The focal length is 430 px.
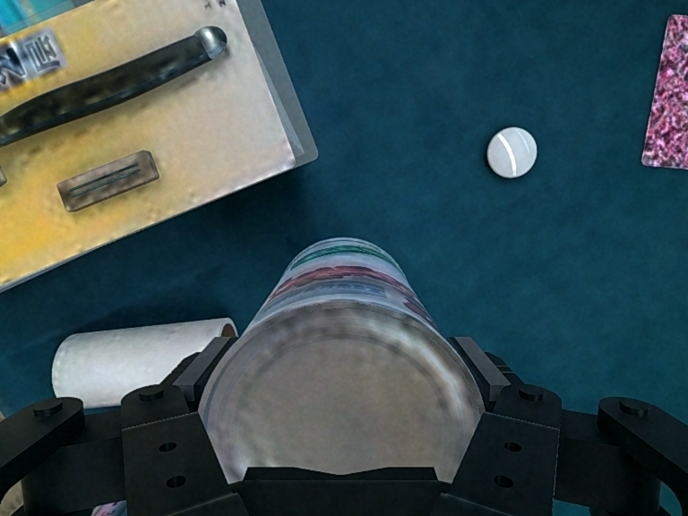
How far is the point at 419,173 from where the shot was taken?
0.270 m

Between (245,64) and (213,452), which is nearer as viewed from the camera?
(213,452)

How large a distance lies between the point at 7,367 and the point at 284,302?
0.287 m

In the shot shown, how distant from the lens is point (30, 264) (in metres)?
0.197

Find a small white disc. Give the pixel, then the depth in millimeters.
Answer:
(511,154), 258 millimeters

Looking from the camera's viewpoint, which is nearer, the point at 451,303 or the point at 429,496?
the point at 429,496

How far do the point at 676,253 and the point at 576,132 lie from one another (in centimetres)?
10.3

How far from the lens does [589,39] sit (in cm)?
25.8

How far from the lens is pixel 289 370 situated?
3.82 inches

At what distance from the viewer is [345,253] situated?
6.52 inches

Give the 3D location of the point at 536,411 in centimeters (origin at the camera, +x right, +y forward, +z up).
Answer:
(3.8, 8.6, -3.1)

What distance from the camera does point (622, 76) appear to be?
261mm

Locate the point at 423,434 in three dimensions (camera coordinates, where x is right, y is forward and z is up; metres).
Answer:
(0.018, 0.100, -0.041)

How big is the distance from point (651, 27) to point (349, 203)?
207 millimetres

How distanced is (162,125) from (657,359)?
1.083ft

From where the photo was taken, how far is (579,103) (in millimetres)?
264

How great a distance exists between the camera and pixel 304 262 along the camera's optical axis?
0.165 meters

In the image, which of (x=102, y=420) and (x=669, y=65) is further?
(x=669, y=65)
